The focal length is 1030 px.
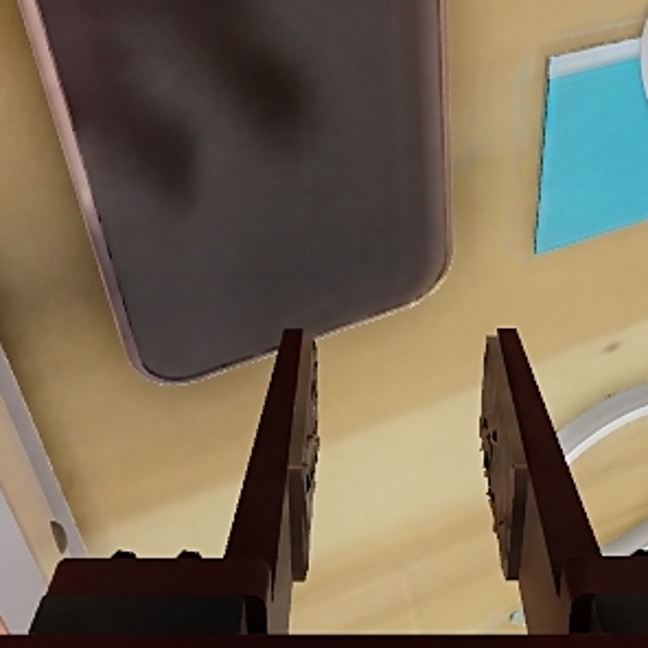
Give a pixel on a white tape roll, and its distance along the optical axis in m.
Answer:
(620, 406), 0.323 m

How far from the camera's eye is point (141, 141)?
0.641 ft

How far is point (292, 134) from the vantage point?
20.7 centimetres

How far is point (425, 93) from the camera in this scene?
0.212 meters

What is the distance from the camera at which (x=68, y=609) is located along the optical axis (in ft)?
0.396

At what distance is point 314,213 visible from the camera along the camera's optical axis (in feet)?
0.728

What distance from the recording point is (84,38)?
0.178 m

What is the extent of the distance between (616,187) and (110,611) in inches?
7.44

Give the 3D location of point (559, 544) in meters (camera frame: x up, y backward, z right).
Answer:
(-0.029, -0.138, 0.031)

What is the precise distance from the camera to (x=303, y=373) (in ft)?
0.578

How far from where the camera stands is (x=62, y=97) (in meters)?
0.183

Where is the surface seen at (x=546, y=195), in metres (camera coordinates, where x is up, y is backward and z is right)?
(0.033, -0.257, 0.057)
